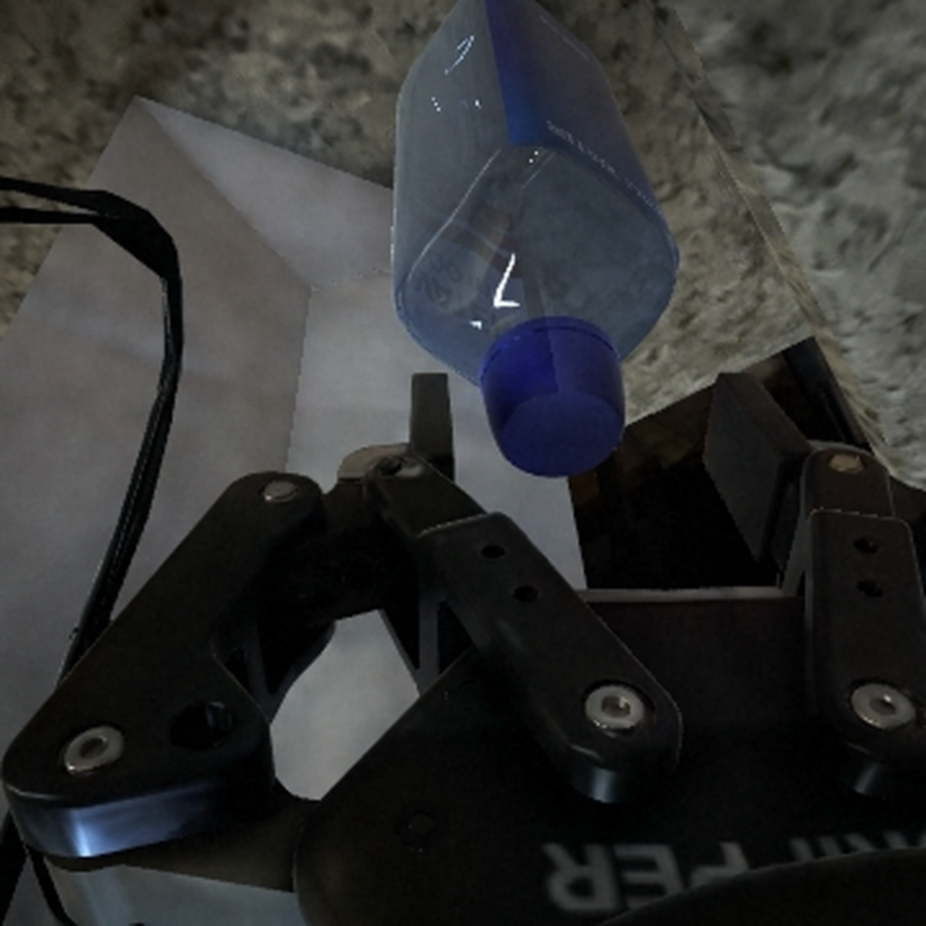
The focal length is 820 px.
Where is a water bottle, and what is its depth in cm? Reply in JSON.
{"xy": [513, 183], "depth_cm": 17.9}
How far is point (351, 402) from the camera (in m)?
0.233
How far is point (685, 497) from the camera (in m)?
1.665
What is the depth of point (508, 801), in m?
0.075
